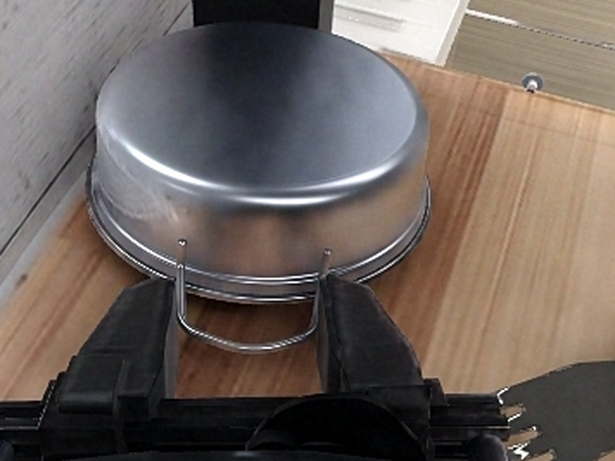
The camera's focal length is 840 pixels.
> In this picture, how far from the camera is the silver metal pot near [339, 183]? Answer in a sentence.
The depth of the silver metal pot near [339, 183] is 19.7cm.
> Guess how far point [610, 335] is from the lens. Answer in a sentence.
Point [610, 335] has a depth from the camera of 22.8cm.
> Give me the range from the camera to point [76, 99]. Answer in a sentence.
Point [76, 99] sits 23.8cm from the camera.
